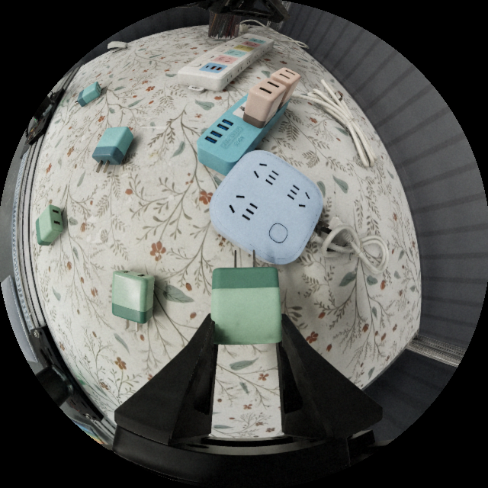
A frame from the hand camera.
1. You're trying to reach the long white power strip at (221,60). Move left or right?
Left.
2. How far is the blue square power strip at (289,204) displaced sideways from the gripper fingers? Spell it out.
Forty-one millimetres right.
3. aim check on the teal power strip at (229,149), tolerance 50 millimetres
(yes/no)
No.
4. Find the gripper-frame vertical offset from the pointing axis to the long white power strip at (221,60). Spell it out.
Two hundred seventy-four millimetres up.
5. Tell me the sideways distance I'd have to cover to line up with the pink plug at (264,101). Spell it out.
Eighteen millimetres right.
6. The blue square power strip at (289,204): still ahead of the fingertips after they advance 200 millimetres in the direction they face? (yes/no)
No.
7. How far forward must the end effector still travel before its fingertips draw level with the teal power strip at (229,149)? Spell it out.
One hundred fourteen millimetres.
